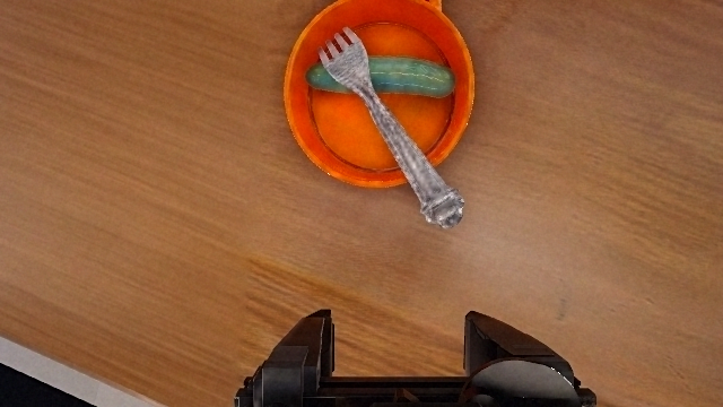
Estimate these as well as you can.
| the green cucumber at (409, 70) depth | 17.6 cm |
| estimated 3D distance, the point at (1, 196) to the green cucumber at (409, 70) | 27.6 cm |
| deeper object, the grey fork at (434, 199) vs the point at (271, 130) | The point at (271, 130) |
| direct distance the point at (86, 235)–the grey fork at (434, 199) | 22.4 cm |
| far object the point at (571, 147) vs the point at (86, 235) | The point at (86, 235) |
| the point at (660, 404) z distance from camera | 20.3 cm |
